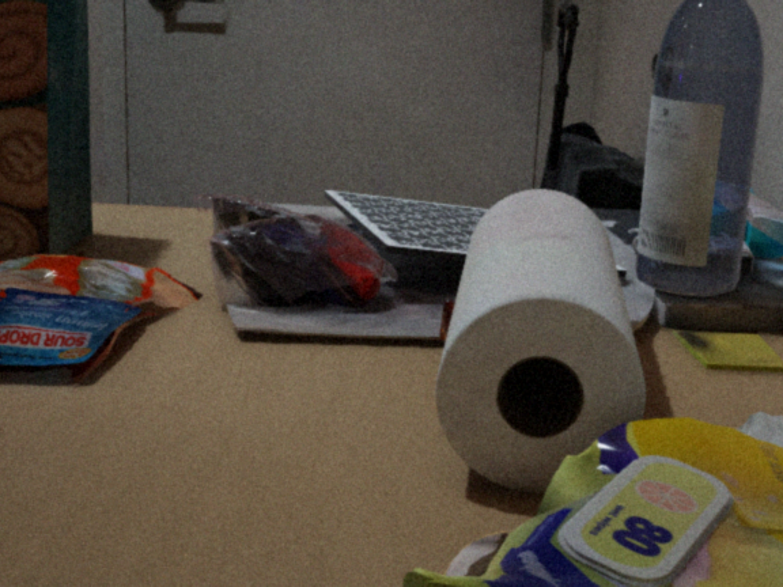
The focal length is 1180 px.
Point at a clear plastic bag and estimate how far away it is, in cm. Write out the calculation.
Position in the image: (299, 246)
Endpoints: (204, 249), (377, 251)
Span in pixels = sqrt((377 - 204)^2 + (251 - 249)^2) = 173 px
Actual span: about 12.8 cm
Distance from the camera = focal length * actual span / span in pixels = 1180 * 12.8 / 173 = 87.3 cm
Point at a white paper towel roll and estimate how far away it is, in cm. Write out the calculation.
Position in the image: (555, 315)
Endpoints: (439, 365), (629, 318)
Span in pixels = sqrt((629 - 439)^2 + (365 - 318)^2) = 196 px
Actual span: about 10.3 cm
Distance from the camera = focal length * actual span / span in pixels = 1180 * 10.3 / 196 = 62.0 cm
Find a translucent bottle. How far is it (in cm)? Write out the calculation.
Position in the image: (706, 102)
Endpoints: (647, 140), (754, 152)
Span in pixels = sqrt((754 - 647)^2 + (152 - 140)^2) = 108 px
Actual span: about 8.1 cm
Distance from the camera = focal length * actual span / span in pixels = 1180 * 8.1 / 108 = 88.5 cm
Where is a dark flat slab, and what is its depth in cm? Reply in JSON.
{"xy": [753, 309], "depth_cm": 89.1}
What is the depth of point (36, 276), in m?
0.835
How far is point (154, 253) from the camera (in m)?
1.005
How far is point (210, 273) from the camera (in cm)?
95.5
